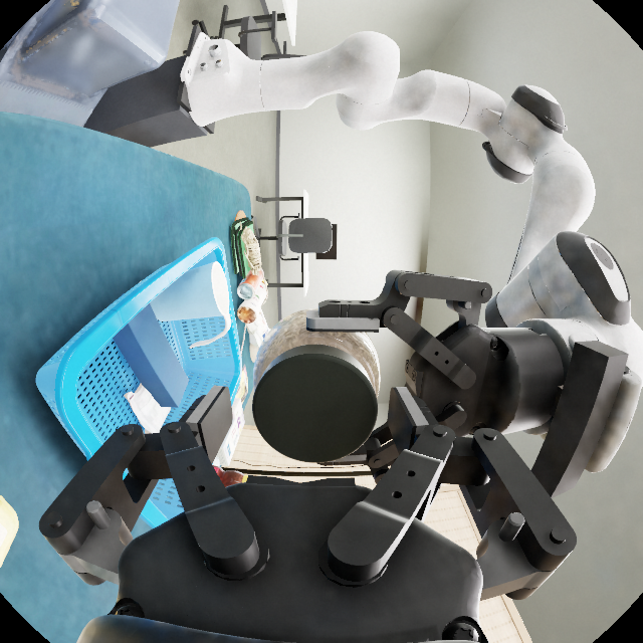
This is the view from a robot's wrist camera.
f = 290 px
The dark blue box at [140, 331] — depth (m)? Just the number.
0.295
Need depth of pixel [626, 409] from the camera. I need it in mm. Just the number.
88
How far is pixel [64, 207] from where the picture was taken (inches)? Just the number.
7.6
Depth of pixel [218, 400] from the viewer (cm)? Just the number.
12.0
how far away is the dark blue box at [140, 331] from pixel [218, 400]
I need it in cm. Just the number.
24.4
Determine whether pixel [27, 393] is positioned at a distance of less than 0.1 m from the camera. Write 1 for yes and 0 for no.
0
